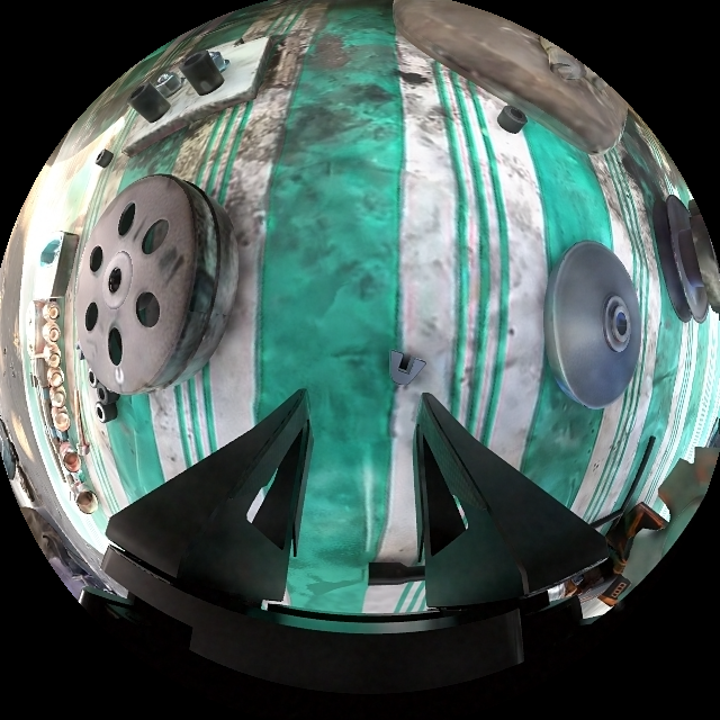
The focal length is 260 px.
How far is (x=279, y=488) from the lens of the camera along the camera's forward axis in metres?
0.079

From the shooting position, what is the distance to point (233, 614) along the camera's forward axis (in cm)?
1.8

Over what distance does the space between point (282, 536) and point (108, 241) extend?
18.6 centimetres

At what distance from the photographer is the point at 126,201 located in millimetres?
87

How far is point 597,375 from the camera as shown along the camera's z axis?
111mm

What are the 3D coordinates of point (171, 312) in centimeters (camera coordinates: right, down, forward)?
(-8.7, -2.2, 9.4)

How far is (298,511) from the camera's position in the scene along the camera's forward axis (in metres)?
0.077

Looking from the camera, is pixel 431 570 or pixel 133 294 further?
pixel 133 294

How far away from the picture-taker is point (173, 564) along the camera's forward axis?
0.074 feet

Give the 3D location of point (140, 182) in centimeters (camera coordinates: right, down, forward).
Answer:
(-13.1, -10.6, 8.5)

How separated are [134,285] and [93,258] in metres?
0.085

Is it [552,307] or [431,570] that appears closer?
[431,570]

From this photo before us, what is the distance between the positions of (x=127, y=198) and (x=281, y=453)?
0.570ft

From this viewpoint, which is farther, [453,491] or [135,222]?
[135,222]

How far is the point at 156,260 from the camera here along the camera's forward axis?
91mm

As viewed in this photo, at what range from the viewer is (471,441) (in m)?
0.061

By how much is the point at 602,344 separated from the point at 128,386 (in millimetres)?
278
